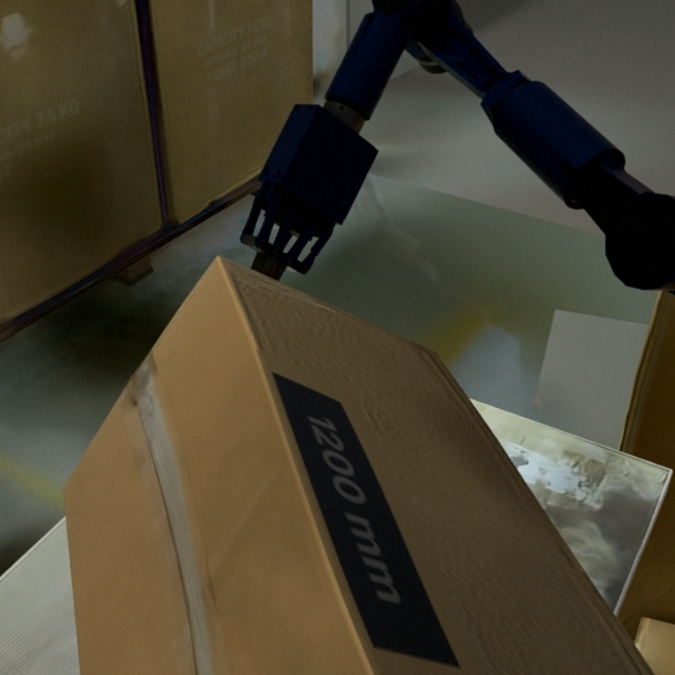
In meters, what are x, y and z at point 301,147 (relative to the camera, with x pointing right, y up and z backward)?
(-0.032, 0.169, -0.811)

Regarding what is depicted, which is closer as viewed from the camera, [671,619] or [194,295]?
[194,295]

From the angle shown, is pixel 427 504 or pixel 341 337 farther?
pixel 341 337

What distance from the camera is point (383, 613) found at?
1.642 feet

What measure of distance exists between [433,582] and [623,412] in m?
1.626

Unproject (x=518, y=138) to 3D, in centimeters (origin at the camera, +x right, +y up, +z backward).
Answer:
(15.2, 16.7, -76.7)

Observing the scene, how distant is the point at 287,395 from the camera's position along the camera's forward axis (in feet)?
2.102

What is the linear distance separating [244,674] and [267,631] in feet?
0.111

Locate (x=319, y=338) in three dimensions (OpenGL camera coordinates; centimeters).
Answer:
(-1.5, -0.1, -76.9)

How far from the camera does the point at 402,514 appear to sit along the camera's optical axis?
59.9cm

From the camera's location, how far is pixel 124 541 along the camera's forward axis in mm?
745

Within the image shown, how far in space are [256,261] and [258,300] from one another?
9.7 cm

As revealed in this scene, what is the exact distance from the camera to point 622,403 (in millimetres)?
2100

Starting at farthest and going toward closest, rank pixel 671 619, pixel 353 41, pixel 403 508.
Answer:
pixel 671 619 → pixel 353 41 → pixel 403 508

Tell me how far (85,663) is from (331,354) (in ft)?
1.022

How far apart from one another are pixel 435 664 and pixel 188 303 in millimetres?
403

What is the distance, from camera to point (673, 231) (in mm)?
665

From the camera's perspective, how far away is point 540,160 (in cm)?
74.8

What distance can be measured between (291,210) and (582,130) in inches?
10.21

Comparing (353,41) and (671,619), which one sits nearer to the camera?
(353,41)

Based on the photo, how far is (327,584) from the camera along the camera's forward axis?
50.3 cm

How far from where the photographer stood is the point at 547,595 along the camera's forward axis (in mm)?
625

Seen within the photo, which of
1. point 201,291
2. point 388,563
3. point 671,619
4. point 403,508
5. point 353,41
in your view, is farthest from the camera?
point 671,619
